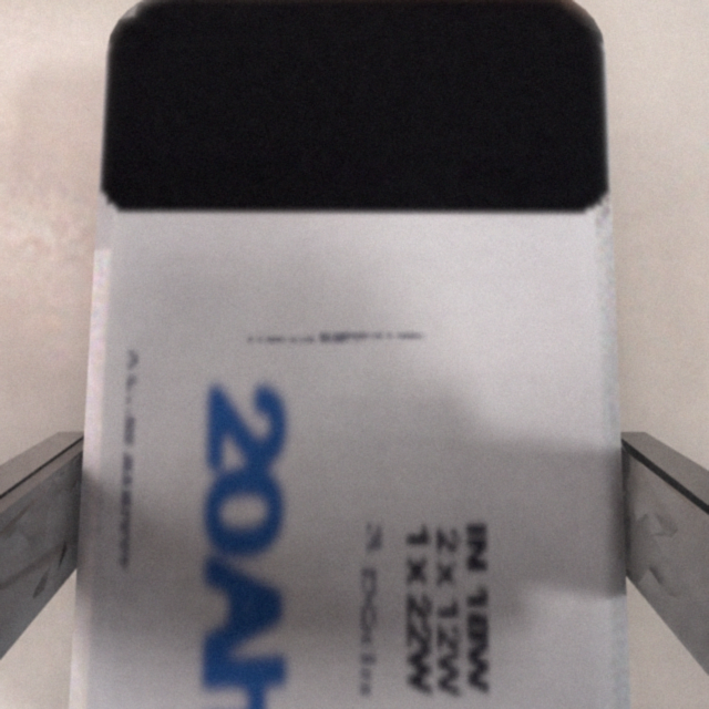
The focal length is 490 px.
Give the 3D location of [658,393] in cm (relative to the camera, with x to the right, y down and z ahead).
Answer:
(7.0, 0.9, 11.4)

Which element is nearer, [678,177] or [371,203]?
[371,203]

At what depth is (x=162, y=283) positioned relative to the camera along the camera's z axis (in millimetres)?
63

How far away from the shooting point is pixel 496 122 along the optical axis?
0.212 ft

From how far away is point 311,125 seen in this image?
0.213 ft

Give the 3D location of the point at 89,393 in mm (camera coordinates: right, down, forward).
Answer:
(-34, 5, 63)

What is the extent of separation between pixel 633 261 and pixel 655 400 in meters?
0.033

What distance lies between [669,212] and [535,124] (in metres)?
0.073

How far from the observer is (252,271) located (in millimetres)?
63

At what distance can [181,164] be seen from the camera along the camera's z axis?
0.065 meters

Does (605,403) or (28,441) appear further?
(28,441)

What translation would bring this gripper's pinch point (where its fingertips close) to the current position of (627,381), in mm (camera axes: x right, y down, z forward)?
(64, -13, 43)

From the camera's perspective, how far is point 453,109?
6.5 cm

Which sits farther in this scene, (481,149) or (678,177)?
(678,177)

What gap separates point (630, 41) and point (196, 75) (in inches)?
4.32

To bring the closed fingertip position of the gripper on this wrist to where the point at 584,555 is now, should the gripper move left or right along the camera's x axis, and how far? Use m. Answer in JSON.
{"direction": "right", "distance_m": 0.029}

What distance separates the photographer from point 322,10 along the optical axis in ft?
0.217

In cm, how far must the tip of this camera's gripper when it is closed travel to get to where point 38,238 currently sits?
10.0

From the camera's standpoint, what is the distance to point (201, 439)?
0.202 feet

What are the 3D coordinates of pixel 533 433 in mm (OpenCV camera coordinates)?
(22, 10, 61)

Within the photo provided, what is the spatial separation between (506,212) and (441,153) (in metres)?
0.011

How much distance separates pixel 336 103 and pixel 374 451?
0.046 meters

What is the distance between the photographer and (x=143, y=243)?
6.4 cm

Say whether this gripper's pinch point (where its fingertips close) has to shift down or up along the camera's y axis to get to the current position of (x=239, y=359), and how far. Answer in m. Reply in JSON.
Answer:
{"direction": "up", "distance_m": 0.018}
